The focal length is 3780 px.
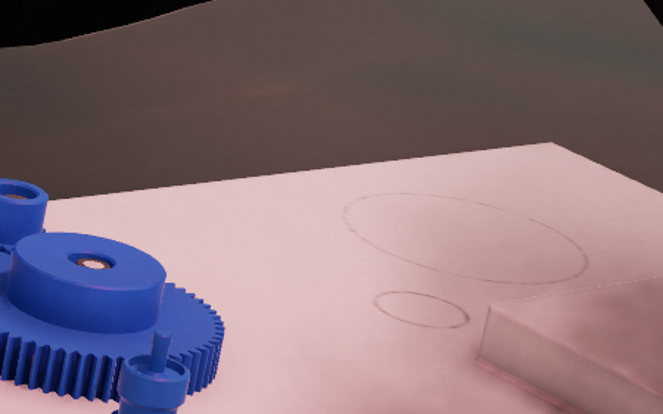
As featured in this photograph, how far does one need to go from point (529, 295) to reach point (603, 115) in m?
0.198

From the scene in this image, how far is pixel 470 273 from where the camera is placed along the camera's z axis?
3.001ft

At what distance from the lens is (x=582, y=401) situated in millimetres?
834

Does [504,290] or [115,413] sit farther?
[504,290]

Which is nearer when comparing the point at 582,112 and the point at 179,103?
the point at 179,103

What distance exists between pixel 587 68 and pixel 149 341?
0.371 m

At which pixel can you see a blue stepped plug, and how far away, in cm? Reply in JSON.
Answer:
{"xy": [143, 377], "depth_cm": 73.2}

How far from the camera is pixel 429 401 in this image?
825 millimetres

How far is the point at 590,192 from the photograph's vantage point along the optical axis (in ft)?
3.274

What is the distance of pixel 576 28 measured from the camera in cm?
118.6

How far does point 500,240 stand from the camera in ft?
3.095

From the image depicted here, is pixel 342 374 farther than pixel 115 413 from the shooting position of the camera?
Yes

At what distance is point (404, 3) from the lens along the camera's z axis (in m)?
1.159

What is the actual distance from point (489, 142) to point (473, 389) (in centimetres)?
22.0

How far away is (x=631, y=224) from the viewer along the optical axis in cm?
97.8

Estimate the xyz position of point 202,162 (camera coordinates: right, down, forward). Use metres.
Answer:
(-0.033, -0.011, 0.980)

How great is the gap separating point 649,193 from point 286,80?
0.118m

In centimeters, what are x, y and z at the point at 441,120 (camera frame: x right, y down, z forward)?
(3.1, -2.4, 106.1)

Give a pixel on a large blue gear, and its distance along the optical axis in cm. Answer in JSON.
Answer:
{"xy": [24, 299], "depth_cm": 80.0}
